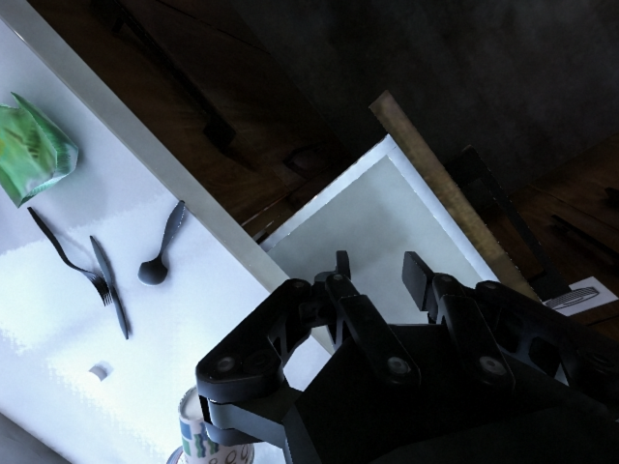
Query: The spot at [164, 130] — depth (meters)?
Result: ~0.305 m
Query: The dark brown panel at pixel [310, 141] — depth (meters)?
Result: ~0.654 m
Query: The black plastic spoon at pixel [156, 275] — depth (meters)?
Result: ~0.296 m
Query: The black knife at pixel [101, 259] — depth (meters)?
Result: ~0.329 m
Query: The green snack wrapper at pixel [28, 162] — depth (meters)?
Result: ~0.260 m
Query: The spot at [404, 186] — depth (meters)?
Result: ~0.318 m
